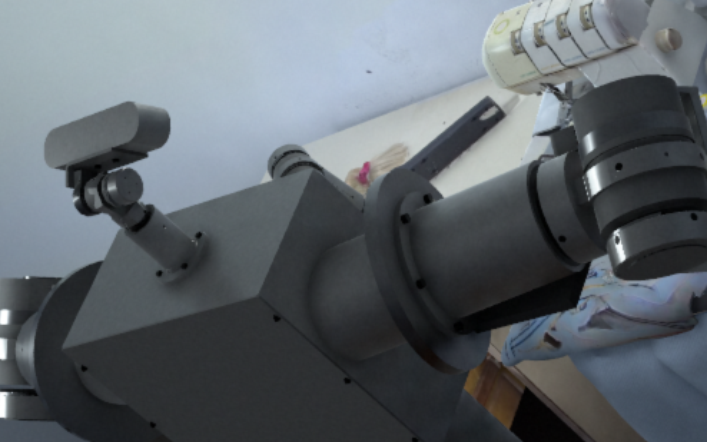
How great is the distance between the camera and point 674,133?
2.364 metres

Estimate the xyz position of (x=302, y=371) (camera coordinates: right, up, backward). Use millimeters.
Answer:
(-53, -155, -2546)

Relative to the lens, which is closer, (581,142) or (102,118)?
(581,142)

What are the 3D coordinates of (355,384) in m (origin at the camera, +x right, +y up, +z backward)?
(0.002, -0.168, -2.531)

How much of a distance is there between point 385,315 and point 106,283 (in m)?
0.383

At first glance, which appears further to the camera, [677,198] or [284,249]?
[284,249]

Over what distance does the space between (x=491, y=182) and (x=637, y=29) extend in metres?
0.776

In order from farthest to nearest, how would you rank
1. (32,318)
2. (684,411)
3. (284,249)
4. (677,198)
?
(684,411), (32,318), (284,249), (677,198)

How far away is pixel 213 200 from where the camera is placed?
265.8 cm

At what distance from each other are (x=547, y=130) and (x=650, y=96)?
1.000m

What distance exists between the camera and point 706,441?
325.5 centimetres

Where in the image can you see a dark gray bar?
(450,136)

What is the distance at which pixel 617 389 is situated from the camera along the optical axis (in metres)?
3.232

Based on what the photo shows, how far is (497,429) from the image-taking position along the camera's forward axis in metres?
2.793

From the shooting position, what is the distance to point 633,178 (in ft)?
7.689

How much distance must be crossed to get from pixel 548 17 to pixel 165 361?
841 millimetres

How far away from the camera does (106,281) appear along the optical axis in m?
2.712

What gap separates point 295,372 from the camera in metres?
2.553
